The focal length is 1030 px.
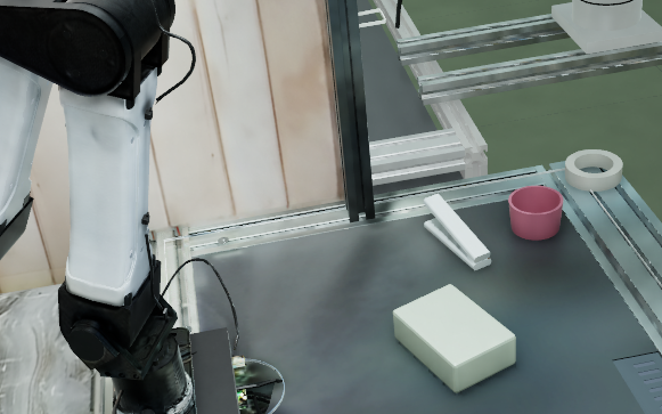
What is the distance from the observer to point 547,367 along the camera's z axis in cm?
94.5

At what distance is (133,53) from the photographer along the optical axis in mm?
683

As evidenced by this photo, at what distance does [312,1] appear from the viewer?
1.084 metres

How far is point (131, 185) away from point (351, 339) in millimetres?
328

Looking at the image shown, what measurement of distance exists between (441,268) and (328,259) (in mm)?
124

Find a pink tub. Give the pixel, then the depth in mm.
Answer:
[528,208], 1148 mm

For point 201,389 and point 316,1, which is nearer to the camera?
point 201,389

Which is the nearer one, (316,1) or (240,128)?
(316,1)

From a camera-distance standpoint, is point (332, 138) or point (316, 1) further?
point (332, 138)

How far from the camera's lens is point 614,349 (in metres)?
0.957

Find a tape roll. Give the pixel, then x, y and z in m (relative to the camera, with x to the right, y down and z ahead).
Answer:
[614, 172], at (0.321, -0.039, 1.173)

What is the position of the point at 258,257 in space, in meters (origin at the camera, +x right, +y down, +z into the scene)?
(-0.081, 0.056, 1.137)

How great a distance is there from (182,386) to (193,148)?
345 mm

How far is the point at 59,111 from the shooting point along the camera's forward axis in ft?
3.651

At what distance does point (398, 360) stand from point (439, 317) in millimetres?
57

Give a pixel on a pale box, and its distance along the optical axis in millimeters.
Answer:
(450, 325), 953 millimeters

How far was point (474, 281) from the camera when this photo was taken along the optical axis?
1063 mm

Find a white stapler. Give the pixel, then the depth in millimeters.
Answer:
(457, 232), 1093 millimeters

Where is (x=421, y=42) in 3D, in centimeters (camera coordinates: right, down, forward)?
(13.0, -23.6, 149.2)

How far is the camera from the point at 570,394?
0.914m

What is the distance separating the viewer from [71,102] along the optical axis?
2.353 feet
